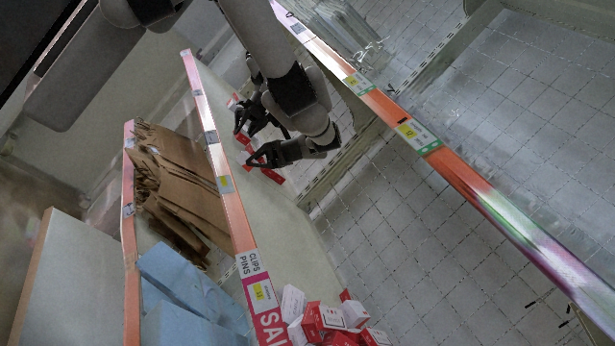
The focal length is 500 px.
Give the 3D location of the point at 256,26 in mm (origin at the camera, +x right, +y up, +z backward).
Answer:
(-85, 242, -819)

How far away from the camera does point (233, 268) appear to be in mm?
1490

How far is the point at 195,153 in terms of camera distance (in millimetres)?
2049

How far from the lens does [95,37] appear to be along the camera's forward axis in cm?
91.0

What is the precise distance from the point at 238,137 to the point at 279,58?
61.2 cm

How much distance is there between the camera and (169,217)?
1.53 m

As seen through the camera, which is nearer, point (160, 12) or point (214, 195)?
point (160, 12)

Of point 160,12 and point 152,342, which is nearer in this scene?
point 160,12

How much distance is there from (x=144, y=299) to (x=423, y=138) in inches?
32.33

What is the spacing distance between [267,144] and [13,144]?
5.517 feet

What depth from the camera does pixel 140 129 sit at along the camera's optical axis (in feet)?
6.58

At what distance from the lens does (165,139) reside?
79.46 inches

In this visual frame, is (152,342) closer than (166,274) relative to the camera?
Yes

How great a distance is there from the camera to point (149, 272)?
1.28 meters

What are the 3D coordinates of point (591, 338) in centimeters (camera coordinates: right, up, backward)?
(30.1, -17.6, -52.6)

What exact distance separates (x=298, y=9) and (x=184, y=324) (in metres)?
0.97

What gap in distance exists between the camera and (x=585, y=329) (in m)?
0.51

